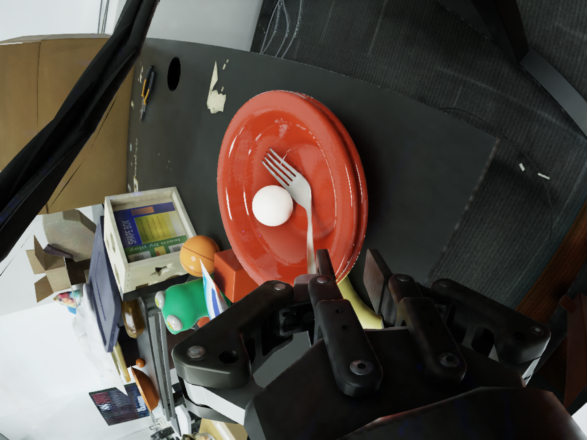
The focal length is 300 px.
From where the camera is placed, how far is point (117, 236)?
0.424 meters

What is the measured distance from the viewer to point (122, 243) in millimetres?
438

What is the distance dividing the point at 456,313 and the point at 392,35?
1044 millimetres

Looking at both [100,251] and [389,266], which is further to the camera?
[100,251]

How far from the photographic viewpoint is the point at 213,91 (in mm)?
394

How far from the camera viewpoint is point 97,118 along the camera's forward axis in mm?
47

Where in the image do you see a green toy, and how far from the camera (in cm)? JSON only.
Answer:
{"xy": [180, 298], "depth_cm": 39.2}

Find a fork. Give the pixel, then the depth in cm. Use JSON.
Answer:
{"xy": [305, 193], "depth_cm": 27.8}

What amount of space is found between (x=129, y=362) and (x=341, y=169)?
3.655ft

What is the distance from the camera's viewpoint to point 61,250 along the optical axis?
0.941 meters

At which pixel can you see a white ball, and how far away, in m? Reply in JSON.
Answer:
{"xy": [266, 209], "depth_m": 0.275}

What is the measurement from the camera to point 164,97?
532mm

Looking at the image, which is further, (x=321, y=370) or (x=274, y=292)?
(x=274, y=292)

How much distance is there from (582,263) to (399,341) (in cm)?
91.1

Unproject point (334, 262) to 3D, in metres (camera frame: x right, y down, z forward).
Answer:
(0.028, 0.030, 0.208)

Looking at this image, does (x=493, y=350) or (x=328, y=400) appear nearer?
(x=328, y=400)

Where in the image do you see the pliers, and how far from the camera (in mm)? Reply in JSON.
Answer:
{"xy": [143, 106], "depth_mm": 614}

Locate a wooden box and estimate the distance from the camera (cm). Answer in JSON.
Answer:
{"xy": [157, 232], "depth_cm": 48.4}

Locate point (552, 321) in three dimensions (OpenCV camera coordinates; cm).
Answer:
(75.0, 29.4, 61.8)

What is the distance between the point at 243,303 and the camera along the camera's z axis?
10.7 centimetres

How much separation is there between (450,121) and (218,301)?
1.035ft

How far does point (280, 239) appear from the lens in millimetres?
302

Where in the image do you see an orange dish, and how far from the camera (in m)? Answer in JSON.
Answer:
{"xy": [148, 388], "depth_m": 0.837}
